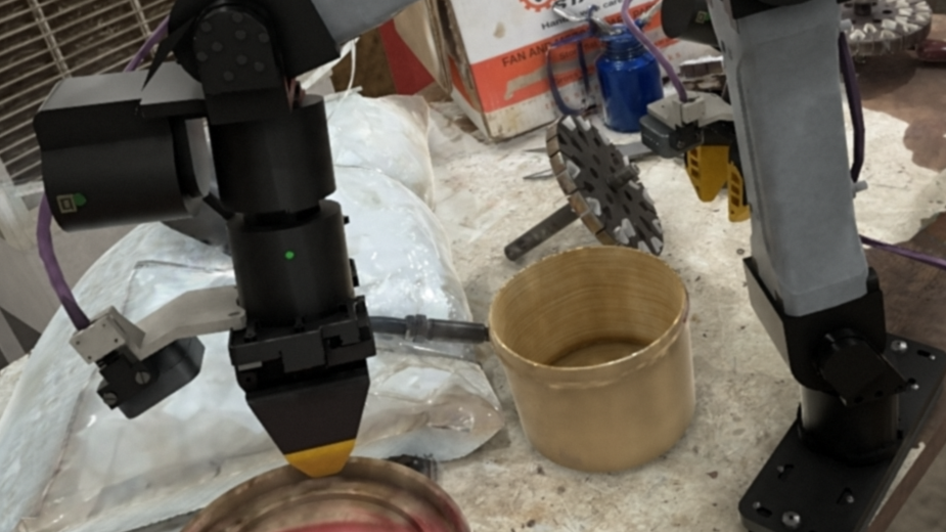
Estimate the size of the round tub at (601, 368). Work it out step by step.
True size ≈ 17.1 cm
Edge pixels: (585, 246), (598, 472)
Size in the image = sqrt((598 - 585)^2 + (472 - 246)^2) = 226 px
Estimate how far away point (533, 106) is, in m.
1.140
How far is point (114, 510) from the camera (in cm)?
67.8
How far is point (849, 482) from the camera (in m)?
0.614
